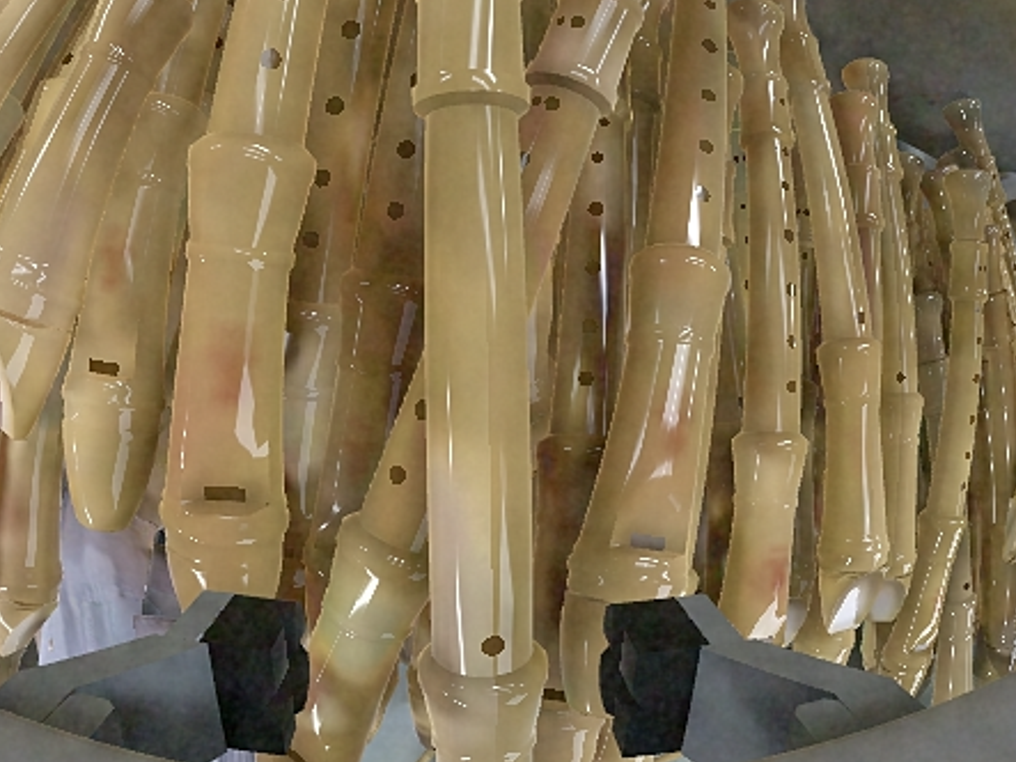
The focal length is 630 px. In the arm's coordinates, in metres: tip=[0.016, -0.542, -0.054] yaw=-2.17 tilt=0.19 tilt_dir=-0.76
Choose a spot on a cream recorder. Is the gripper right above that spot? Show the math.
Cream recorder: pixel (469, 570)
Going straight down, the gripper lands at: (449, 583)
Offset right in the picture ≈ 0.004 m
Offset up in the picture ≈ 0.003 m
Picture right, in the arm's axes = (cos(yaw), sin(yaw)) = (cos(-2.17), sin(-2.17)) = (-0.564, -0.826)
Picture up, in the arm's axes = (-sin(yaw), cos(yaw)) = (0.826, -0.564)
Move = offset right * picture right + offset up * picture up = 0.004 * (-0.564, -0.826) + 0.003 * (0.826, -0.564) = (0.000, -0.005) m
Target = tip + move = (0.016, -0.542) + (0.000, -0.005) = (0.016, -0.547) m
Distance to move = sqrt(0.000^2 + (-0.005)^2) = 0.005 m
Lined up (within 0.02 m)? 0.005 < 0.02, so yes
